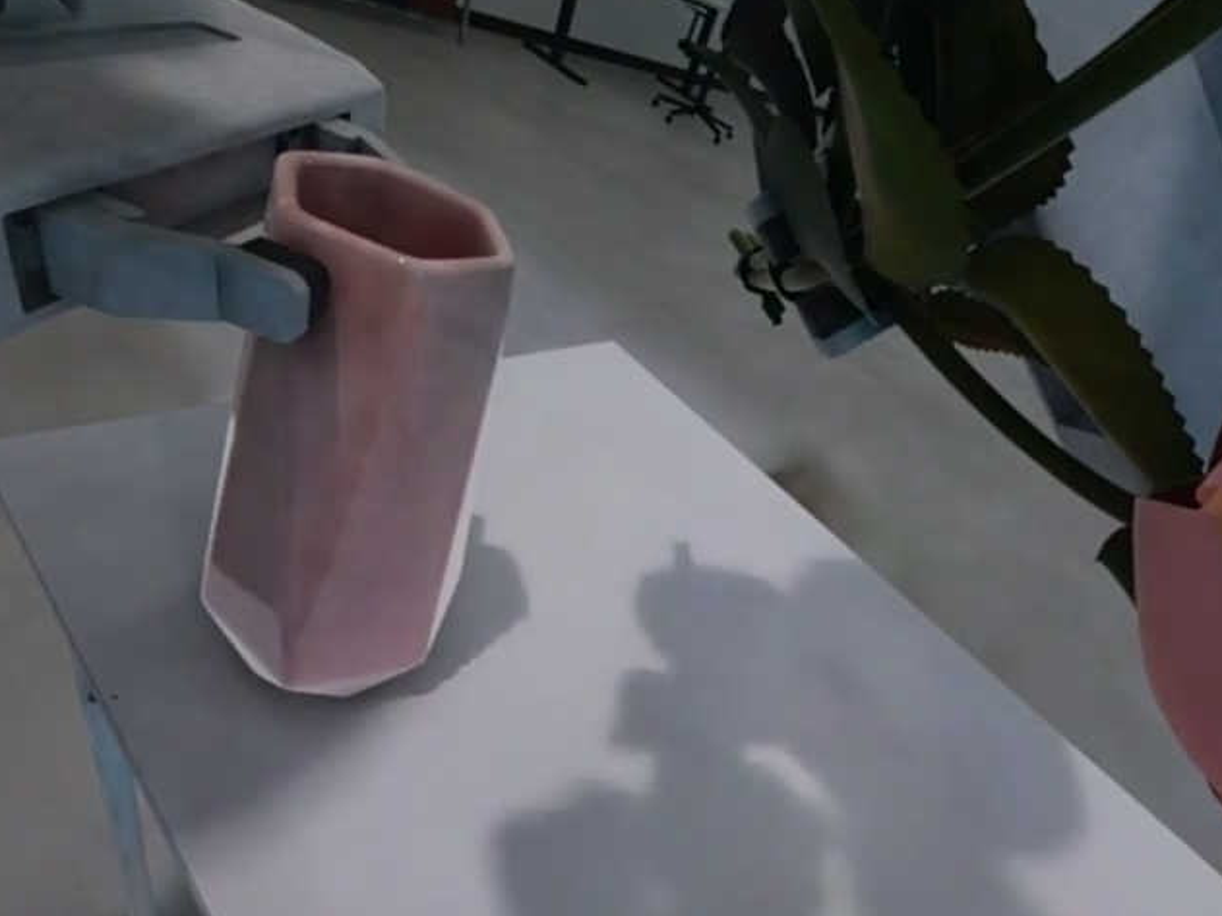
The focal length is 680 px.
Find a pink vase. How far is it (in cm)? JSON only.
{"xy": [341, 519], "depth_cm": 21.0}
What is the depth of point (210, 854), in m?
0.23
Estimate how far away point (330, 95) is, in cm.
23.0
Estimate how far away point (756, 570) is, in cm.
44.3
